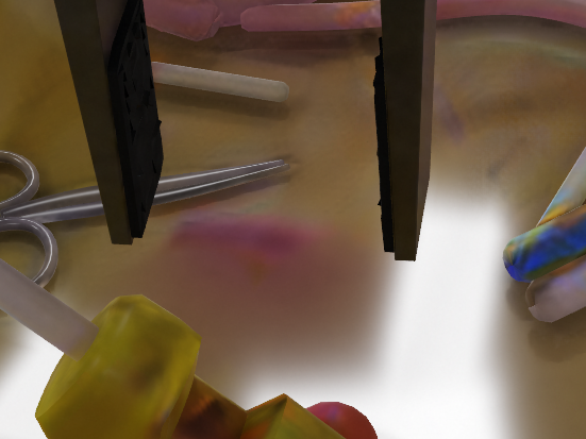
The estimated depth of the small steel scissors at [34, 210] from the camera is 66 centimetres.
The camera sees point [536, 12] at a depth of 71 centimetres.
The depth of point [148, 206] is 53 centimetres.
